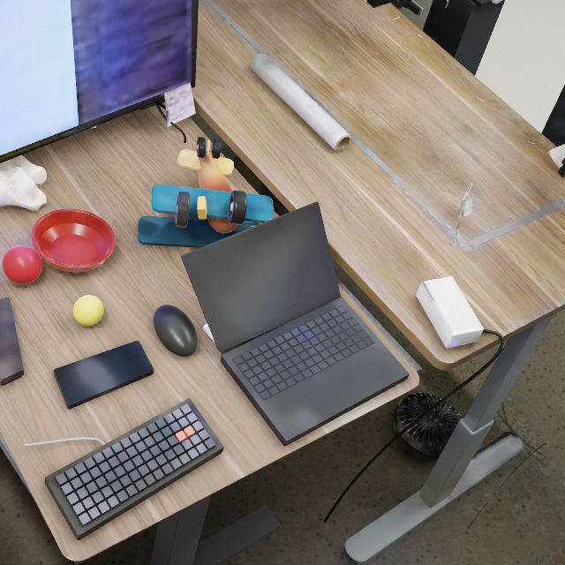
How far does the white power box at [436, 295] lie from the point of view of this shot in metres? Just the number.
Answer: 2.02
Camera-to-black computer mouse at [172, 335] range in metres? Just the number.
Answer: 1.90
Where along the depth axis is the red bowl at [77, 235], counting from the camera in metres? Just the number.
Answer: 2.06
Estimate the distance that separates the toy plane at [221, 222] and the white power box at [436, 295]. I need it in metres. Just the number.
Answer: 0.45
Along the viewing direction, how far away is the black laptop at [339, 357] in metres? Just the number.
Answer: 1.96
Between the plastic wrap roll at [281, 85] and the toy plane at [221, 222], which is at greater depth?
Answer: plastic wrap roll
